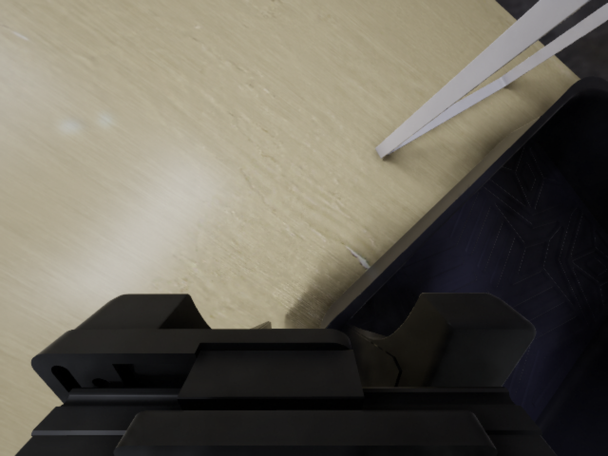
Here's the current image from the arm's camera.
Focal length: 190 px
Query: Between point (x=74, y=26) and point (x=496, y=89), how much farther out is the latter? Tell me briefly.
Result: Roughly 0.067m farther from the camera.
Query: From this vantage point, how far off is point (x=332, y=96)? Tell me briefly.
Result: Approximately 0.201m.
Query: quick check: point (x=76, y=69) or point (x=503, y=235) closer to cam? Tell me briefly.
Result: point (x=76, y=69)
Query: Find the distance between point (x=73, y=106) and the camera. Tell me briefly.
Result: Approximately 0.162m.
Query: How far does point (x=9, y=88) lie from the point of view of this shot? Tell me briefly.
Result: It's about 0.156m away.
